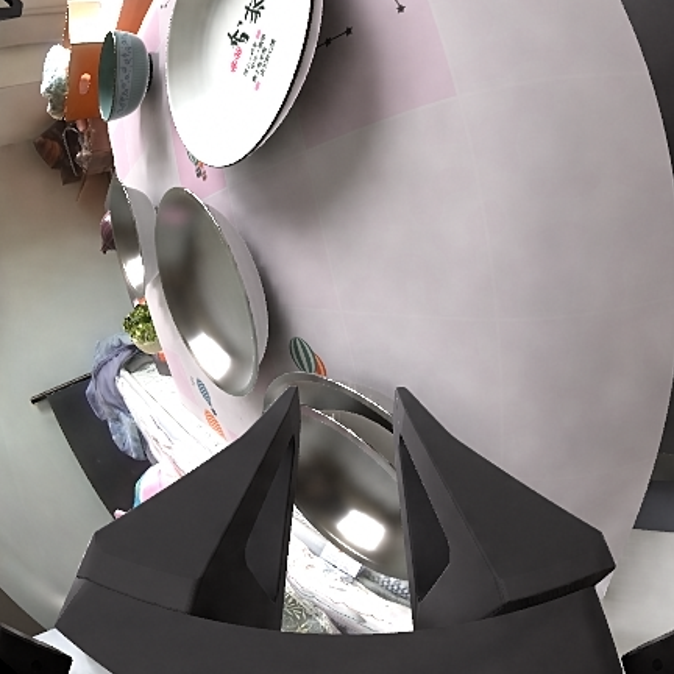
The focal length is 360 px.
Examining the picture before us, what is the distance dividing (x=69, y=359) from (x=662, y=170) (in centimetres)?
208.5

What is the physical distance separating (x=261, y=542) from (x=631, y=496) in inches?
8.27

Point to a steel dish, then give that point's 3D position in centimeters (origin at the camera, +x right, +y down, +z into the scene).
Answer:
(203, 242), at (-12.6, -8.5, 30.8)

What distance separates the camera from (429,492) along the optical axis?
0.066 meters

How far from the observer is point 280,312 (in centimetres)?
26.1

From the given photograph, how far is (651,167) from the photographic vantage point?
89mm

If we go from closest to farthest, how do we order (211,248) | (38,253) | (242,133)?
1. (242,133)
2. (211,248)
3. (38,253)

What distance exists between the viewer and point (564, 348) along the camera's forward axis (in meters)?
0.133

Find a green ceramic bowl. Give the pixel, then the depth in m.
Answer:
[125, 49], 0.229 m

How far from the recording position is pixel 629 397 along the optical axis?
0.422ft

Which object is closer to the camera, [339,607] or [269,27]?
[269,27]

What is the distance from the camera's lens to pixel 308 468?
28.3cm

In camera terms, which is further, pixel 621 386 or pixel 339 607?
pixel 339 607

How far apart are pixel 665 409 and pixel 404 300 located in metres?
0.154

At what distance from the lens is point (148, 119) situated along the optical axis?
320 millimetres

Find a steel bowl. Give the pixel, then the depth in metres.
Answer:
[124,206], 0.410 metres

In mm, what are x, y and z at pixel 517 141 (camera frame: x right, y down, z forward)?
(69, -72, 108)

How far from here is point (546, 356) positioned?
13.8cm

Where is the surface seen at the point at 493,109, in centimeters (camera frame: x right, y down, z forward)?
(6.1, -8.5, 10.7)

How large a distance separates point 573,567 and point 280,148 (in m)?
0.225
